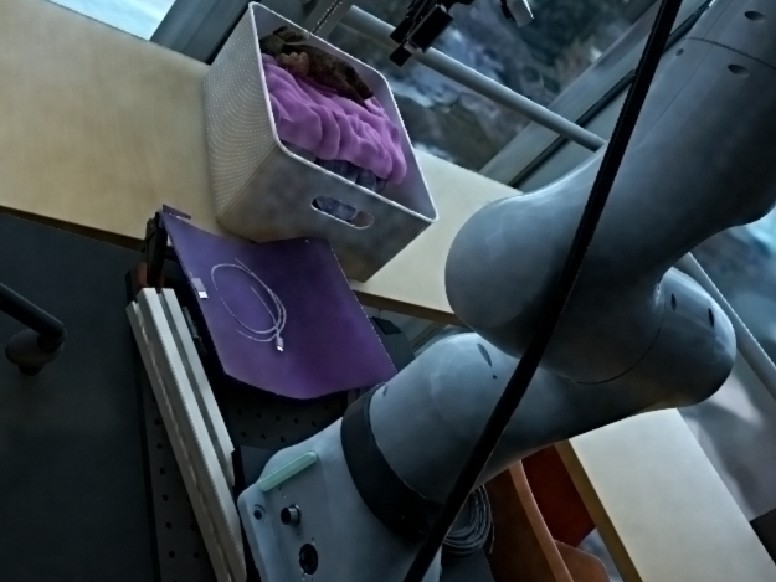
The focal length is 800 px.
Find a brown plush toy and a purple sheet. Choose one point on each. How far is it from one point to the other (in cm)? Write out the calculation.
Brown plush toy: at (339, 78), depth: about 123.2 cm
Purple sheet: at (350, 346), depth: about 96.7 cm
Difference across the image: about 36.4 cm
Depth difference = 123.2 - 96.7 = 26.5 cm
Straight-line distance = sqrt(difference across the image^2 + depth difference^2) = sqrt(36.4^2 + 26.5^2) = 45.0 cm
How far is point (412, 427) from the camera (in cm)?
62.3
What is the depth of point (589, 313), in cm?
50.8
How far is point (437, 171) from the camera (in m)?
1.683
